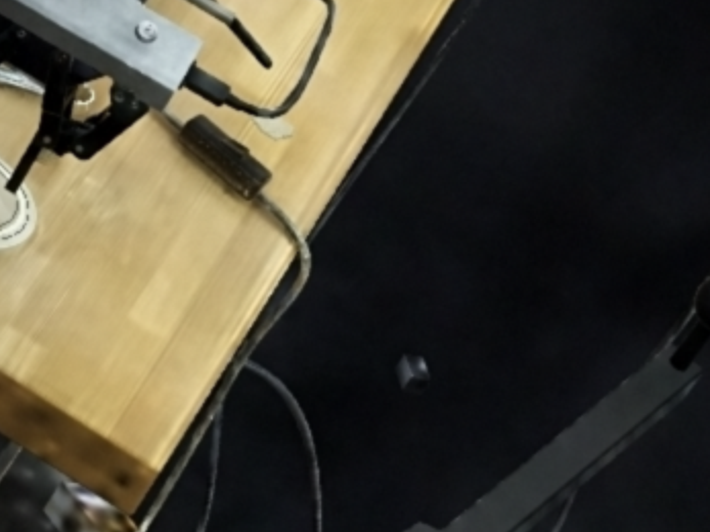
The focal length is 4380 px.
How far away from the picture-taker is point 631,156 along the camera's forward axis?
433.3 cm

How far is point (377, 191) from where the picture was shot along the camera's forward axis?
4.074 metres

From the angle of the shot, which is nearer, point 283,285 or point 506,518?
point 506,518

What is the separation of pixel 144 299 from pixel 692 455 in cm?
157.5

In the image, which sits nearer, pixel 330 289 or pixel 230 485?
pixel 230 485

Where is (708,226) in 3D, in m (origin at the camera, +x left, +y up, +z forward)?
(-0.347, 0.039, 4.309)

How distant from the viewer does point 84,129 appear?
243.8 centimetres

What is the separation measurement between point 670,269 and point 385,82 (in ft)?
4.795

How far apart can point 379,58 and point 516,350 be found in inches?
47.76

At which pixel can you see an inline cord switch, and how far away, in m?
(236,172), 2.614 m

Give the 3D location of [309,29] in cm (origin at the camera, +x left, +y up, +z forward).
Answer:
(2.9, 15.0, 279.2)

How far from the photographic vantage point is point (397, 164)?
412.3 cm

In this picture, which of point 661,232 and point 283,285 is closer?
point 283,285

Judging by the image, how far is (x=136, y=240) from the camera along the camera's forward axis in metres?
2.539

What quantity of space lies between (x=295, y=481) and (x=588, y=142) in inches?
29.22

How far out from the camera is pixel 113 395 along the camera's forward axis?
2.423 metres

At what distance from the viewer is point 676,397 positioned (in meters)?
1.956

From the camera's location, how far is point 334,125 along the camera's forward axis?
272.5cm
